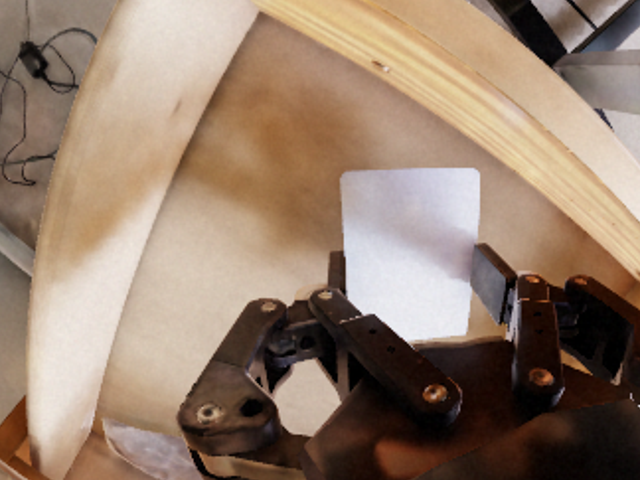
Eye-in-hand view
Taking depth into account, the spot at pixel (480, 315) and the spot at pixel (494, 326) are 16 mm apart.
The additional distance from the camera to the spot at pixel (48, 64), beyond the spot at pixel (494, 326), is 484 mm.
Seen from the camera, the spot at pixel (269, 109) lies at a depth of 184 mm.
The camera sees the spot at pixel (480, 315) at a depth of 226 mm.
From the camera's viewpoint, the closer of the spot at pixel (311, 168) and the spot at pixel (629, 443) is the spot at pixel (629, 443).
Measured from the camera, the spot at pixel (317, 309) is 117 mm away.
